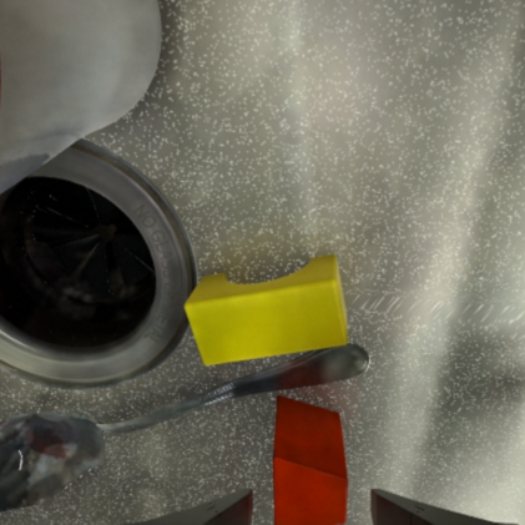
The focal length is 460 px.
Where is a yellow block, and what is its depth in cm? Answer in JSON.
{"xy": [298, 316], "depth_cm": 17.7}
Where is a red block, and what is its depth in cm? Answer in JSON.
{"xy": [301, 445], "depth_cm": 20.0}
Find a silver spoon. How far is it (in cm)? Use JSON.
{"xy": [50, 444], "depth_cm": 23.7}
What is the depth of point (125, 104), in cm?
15.3
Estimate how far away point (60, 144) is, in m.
0.107
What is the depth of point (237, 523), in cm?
16.5
